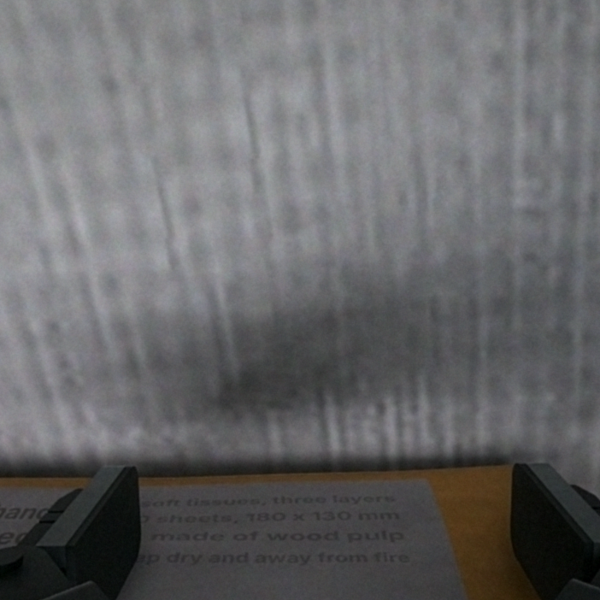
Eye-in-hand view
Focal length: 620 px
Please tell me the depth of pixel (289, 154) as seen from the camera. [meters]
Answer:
Pixel (289, 154) sits about 0.147 meters away.
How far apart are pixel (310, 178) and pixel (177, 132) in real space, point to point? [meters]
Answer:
Looks like 0.033 meters.
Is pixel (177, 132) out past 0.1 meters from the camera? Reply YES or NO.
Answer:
YES.
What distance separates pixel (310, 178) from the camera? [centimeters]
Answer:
14.9 centimeters, roughly.
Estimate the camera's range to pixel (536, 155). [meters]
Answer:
Its depth is about 0.147 meters.
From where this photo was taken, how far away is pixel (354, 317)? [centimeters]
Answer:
About 16.2 centimeters from the camera.
